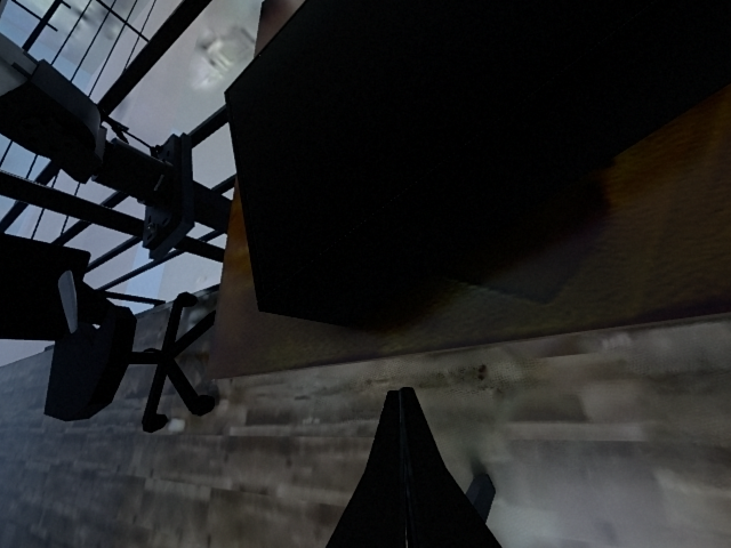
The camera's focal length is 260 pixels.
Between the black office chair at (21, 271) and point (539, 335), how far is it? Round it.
1.80 m
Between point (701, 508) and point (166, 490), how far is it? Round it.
2.01 m
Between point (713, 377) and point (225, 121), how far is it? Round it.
1.36 m
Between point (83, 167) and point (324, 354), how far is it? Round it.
0.37 m
